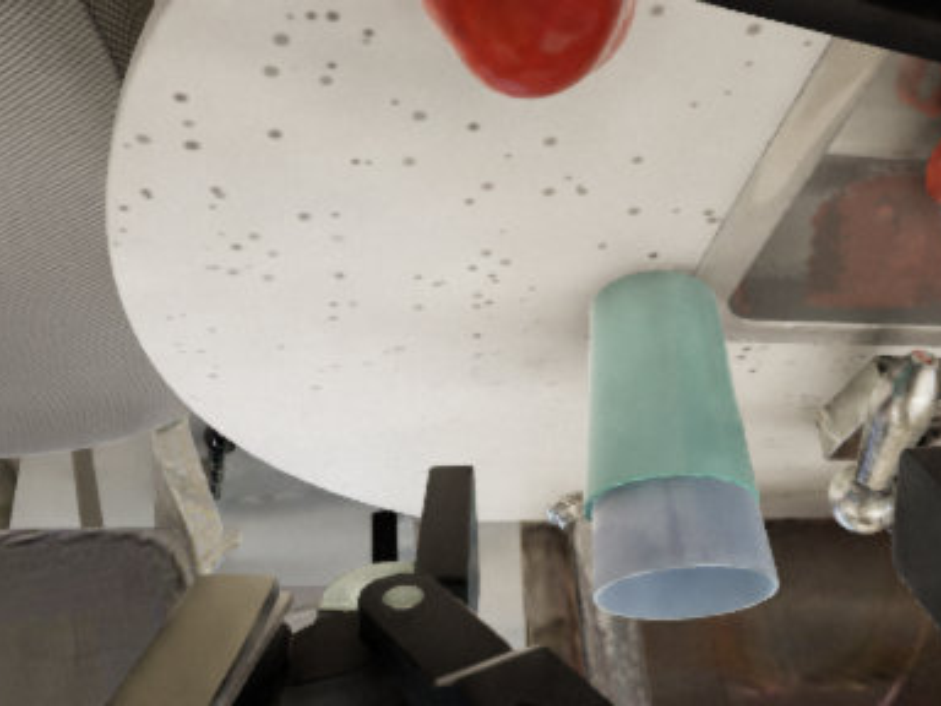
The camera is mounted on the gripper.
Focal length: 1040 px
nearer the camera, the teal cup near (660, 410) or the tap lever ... The teal cup.
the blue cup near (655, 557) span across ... 0.045 metres.
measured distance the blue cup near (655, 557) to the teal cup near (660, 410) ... 0.040 metres.
